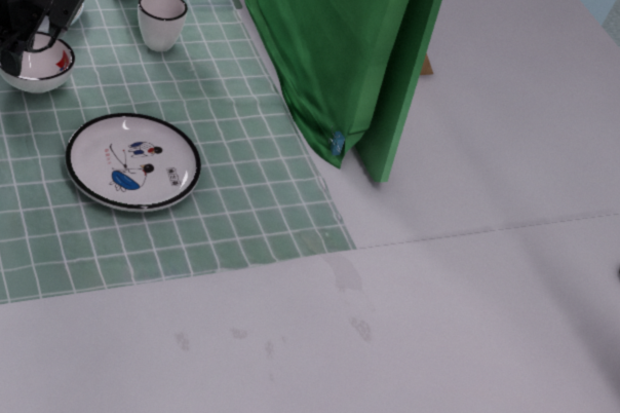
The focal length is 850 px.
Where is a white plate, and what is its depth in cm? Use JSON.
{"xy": [138, 152], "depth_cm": 120.7}
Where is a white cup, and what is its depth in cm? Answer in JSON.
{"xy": [163, 26], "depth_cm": 130.5}
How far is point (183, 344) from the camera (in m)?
1.032
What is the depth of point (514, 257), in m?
1.235
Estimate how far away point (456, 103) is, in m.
1.436
